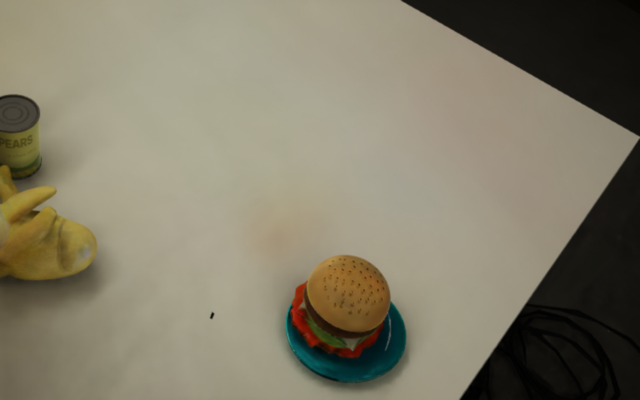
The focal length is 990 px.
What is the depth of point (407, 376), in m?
0.808
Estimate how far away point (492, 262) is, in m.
0.901
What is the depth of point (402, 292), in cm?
86.1
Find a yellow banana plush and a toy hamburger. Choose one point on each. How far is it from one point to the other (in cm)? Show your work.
Yellow banana plush: pixel (63, 247), depth ≈ 77.6 cm
Toy hamburger: pixel (332, 307), depth ≈ 76.2 cm
Gap across the image ≈ 21.4 cm
Depth gap = 77.6 − 76.2 = 1.4 cm
Straight-line distance = √(gap across the image² + depth gap²) = √(21.4² + 1.4²) = 21.4 cm
